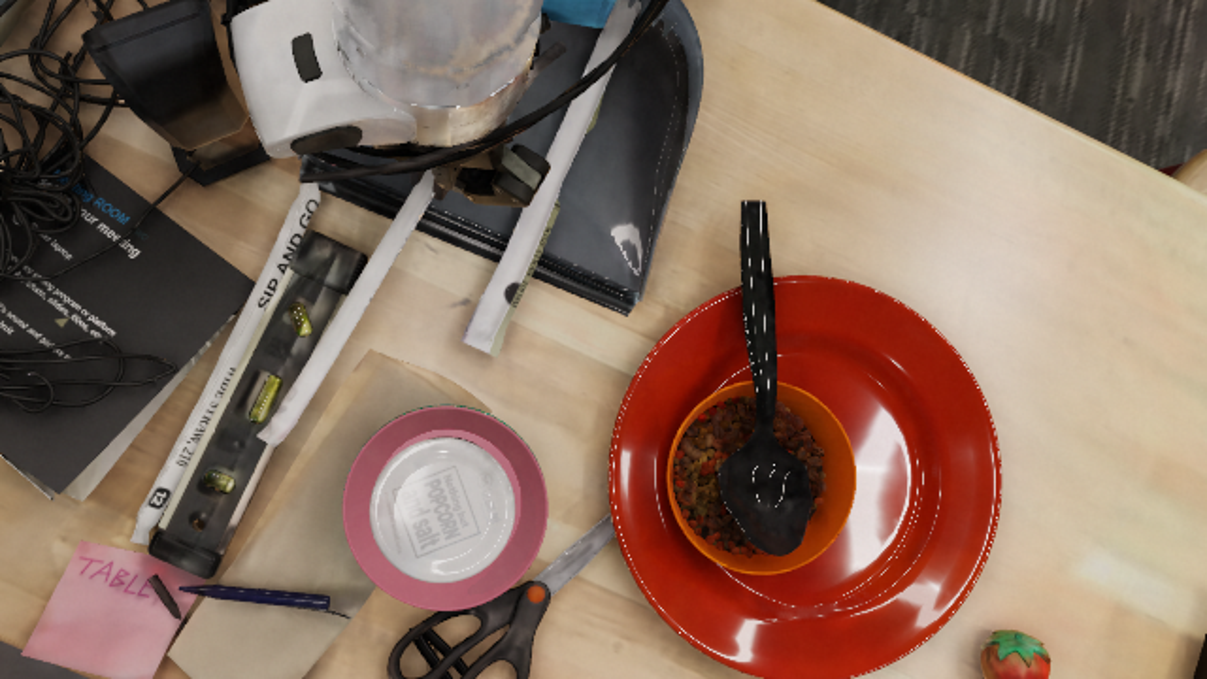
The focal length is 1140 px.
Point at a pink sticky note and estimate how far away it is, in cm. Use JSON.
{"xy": [99, 612], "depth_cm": 68.8}
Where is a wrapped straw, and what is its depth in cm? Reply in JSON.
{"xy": [351, 317], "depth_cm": 67.6}
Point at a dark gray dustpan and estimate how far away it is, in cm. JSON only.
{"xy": [638, 159], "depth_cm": 75.5}
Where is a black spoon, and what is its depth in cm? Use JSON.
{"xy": [766, 500], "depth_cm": 70.5}
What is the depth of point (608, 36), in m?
0.745
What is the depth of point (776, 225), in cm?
76.7
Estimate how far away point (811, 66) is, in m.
0.779
